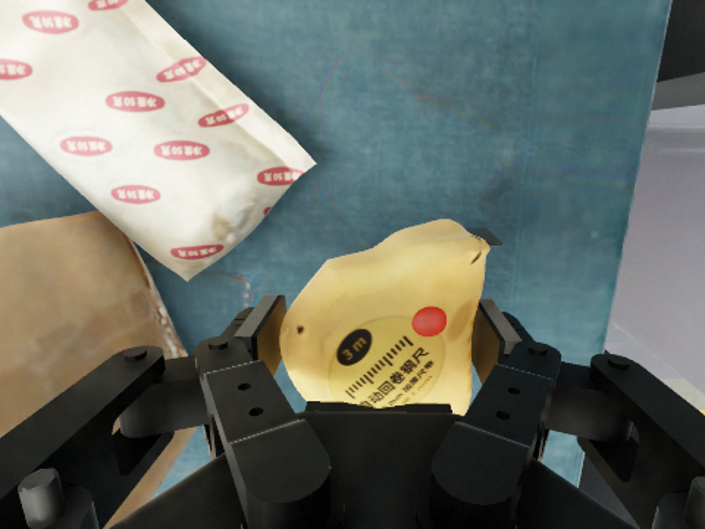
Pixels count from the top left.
- fingertip-to-red patterned snack bag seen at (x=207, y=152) distance (centimetres): 11.3
